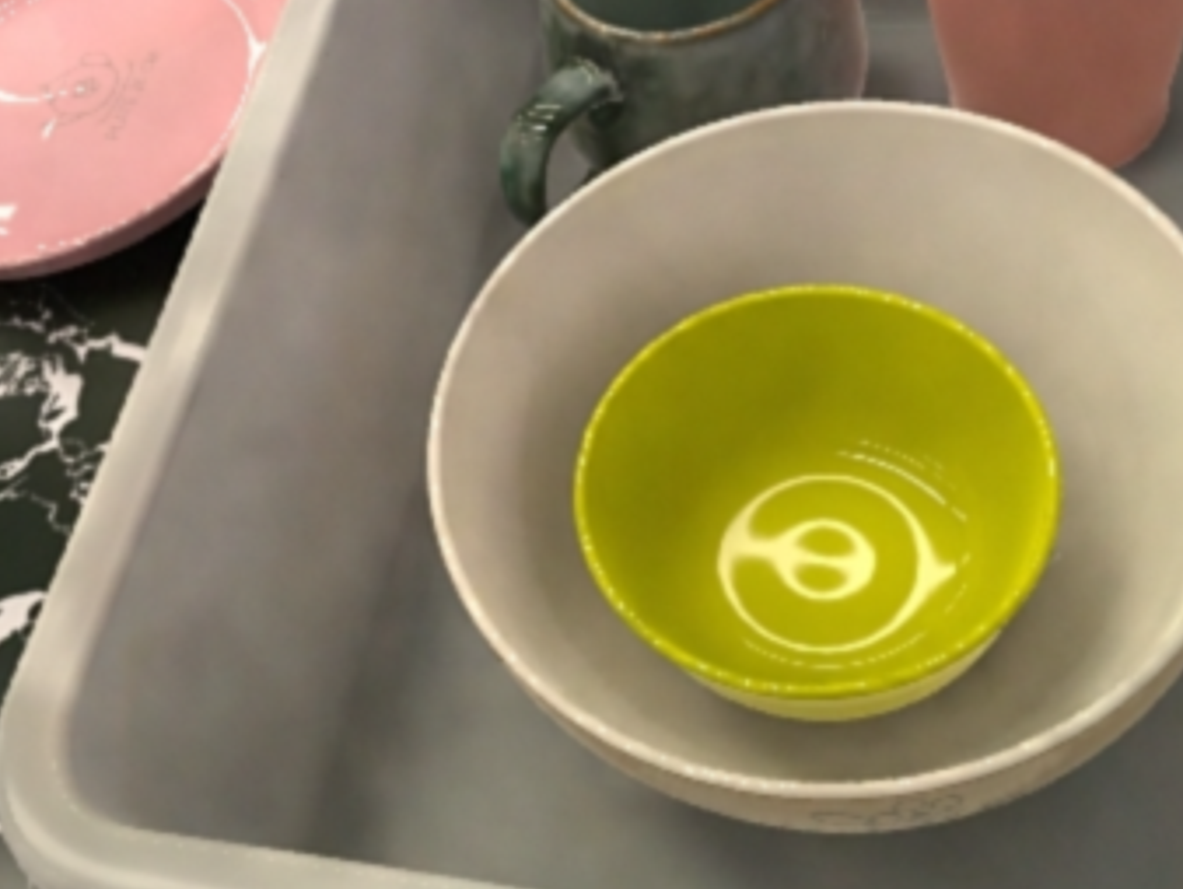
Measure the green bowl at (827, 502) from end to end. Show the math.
True size: about 11.4 cm
Endpoints: (637, 357), (1000, 629)
Apparent size = sqrt((1000 - 637)^2 + (629 - 357)^2) = 454 px
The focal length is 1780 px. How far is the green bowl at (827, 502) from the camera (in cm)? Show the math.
Distance = focal length * true size / apparent size = 1780 * 11.4 / 454 = 44.7 cm
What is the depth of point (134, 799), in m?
0.387
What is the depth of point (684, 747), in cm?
43.1
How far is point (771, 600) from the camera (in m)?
0.457
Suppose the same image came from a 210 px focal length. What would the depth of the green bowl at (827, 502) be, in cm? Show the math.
Distance = focal length * true size / apparent size = 210 * 11.4 / 454 = 5.3 cm
